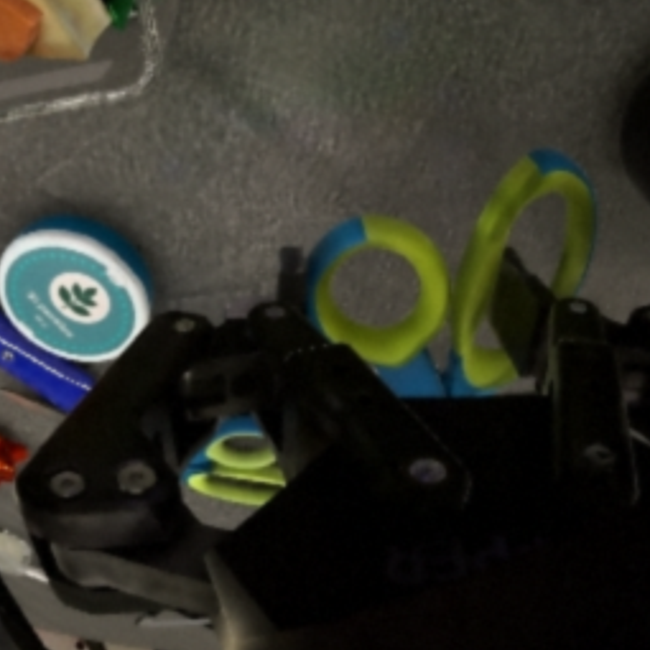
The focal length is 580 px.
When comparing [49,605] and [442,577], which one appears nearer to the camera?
[442,577]

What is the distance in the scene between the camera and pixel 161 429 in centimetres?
10.0

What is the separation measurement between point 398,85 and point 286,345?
0.150 metres

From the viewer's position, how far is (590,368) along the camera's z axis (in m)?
0.095

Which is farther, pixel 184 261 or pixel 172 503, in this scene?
pixel 184 261

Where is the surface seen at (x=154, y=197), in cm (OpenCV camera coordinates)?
(-7.6, -5.5, 24.6)

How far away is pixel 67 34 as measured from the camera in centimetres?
14.7

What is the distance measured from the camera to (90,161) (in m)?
0.233

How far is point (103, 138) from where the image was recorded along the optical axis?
0.226m

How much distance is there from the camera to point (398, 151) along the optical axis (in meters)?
0.237

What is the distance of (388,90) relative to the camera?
8.61 inches

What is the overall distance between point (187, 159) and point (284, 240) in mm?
58

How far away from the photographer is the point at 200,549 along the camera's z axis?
0.078 metres

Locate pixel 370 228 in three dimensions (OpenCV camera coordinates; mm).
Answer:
(12, -25, 147)

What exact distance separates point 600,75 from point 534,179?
0.397 ft

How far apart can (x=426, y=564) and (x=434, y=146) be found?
0.200 metres

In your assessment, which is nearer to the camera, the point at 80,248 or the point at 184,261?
the point at 80,248
